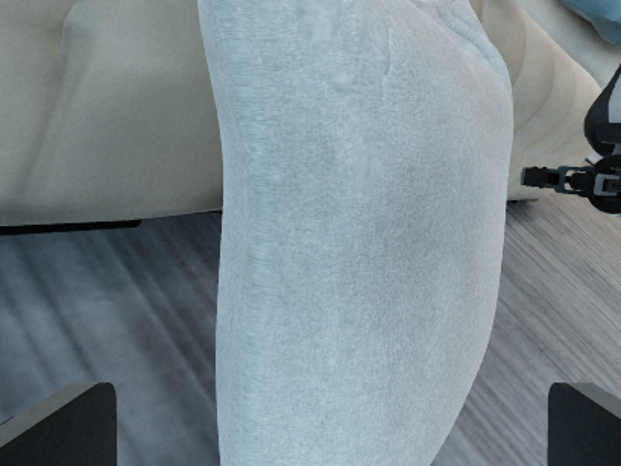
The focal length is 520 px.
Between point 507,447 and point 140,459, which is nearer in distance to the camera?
point 140,459

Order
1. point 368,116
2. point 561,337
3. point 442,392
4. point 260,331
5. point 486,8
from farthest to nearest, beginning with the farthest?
point 561,337, point 486,8, point 442,392, point 260,331, point 368,116

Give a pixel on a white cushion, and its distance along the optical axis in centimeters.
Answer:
(318, 155), 20.3 centimeters

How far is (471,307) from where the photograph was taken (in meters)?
0.32

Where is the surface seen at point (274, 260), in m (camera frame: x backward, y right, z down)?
(-0.218, -0.015, 0.011)

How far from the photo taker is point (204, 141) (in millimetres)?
427

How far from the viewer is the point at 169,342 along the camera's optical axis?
17.68 inches

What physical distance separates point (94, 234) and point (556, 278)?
44.01 inches

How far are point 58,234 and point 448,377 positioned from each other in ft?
1.17

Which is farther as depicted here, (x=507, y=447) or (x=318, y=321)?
(x=507, y=447)

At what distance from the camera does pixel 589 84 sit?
3.901 feet

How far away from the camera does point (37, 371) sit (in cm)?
36.7

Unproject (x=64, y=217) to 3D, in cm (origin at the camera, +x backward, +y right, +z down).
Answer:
(-40.1, -18.5, -1.1)

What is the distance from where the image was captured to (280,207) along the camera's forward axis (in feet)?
0.69

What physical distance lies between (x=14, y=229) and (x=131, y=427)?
193 mm

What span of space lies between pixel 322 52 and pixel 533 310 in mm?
947

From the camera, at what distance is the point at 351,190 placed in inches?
8.38

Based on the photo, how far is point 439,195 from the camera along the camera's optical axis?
24.1 cm
